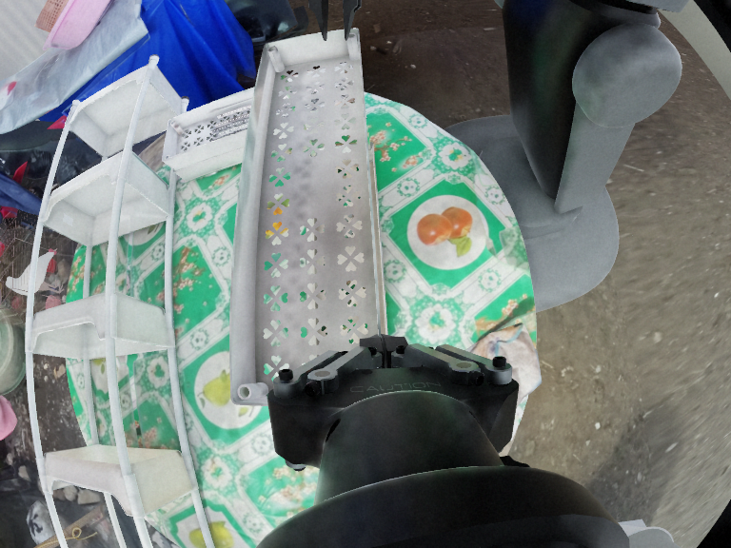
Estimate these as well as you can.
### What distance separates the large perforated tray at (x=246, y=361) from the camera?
about 22.3 cm

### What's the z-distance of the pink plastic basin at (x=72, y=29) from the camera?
about 53.4 cm

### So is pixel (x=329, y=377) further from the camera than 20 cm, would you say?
no

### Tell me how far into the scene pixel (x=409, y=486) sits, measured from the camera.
about 3.6 cm

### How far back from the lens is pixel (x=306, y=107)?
about 49.6 cm

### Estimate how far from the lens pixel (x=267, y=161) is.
about 28.2 cm

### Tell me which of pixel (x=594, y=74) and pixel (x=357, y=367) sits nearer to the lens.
pixel (x=357, y=367)

